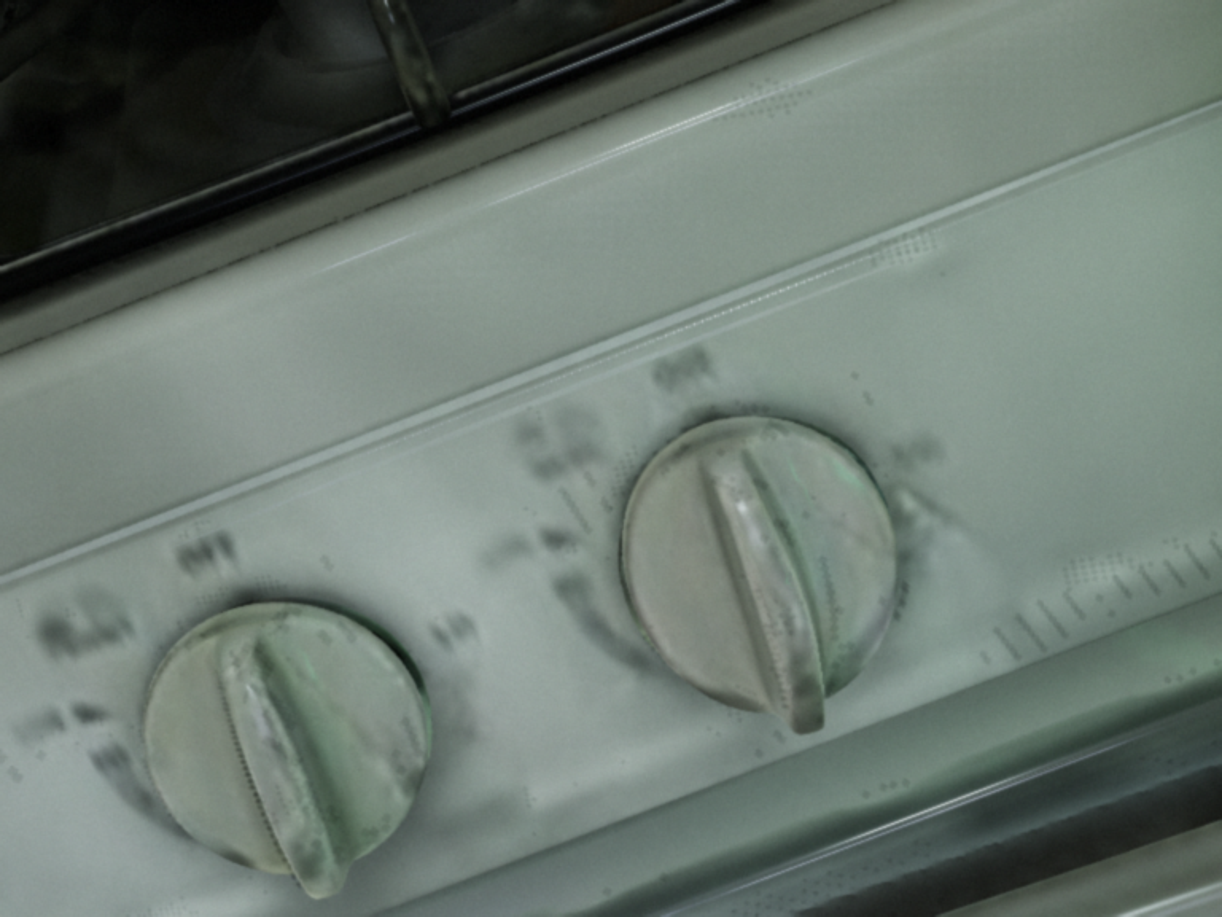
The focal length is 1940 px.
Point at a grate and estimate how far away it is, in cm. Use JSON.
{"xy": [241, 193], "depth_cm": 36.6}
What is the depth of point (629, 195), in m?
0.323
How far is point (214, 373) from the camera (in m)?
0.327
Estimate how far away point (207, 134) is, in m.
0.451
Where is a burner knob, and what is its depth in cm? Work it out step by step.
Pixel: (778, 581)
Edge pixels: (678, 674), (846, 443)
Size in pixels = sqrt((846 - 678)**2 + (674 - 443)**2) = 286 px
Actual size ~ 5.1 cm
Distance from the camera = focal length * actual size / size in pixels = 1940 * 5.1 / 286 = 34.6 cm
